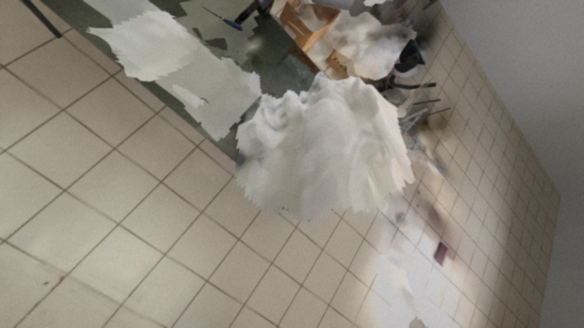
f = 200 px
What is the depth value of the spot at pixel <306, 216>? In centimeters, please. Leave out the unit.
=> 92.8
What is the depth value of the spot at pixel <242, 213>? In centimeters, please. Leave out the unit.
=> 161.8
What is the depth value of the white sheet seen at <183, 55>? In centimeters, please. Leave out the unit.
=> 82.0
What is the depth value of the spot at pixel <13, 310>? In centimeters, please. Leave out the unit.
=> 109.4
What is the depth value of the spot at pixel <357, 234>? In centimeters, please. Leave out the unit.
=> 204.1
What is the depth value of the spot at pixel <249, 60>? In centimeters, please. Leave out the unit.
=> 105.2
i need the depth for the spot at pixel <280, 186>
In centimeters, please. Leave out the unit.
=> 95.1
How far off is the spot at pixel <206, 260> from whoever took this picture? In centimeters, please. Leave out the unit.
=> 148.5
